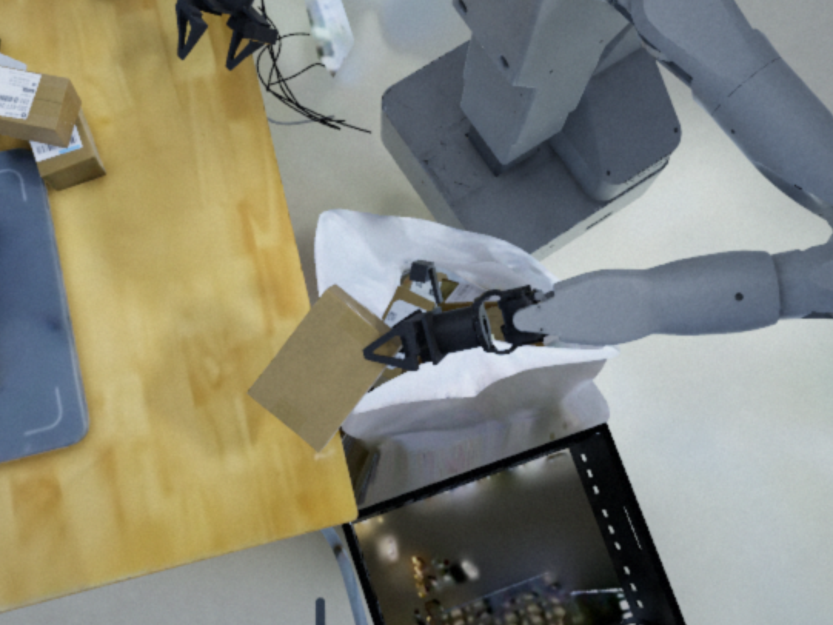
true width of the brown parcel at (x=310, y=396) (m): 0.13
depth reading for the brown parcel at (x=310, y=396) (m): 1.38
